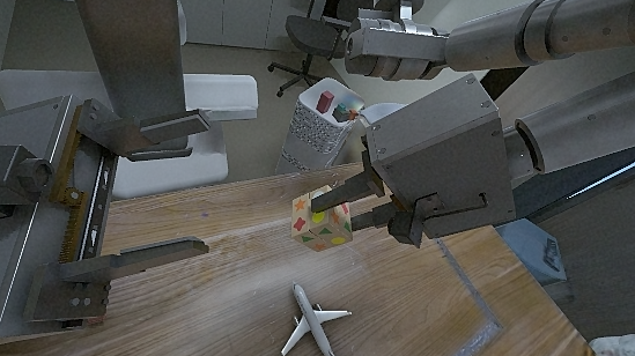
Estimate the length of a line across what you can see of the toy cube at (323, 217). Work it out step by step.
Real span ≈ 7.1 cm
Opposite edges: (291, 228), (349, 210)
Span in pixels = √((349 - 291)² + (228 - 210)²) = 61 px
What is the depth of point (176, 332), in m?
0.357
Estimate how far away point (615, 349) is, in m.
0.617
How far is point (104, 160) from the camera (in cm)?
18.8
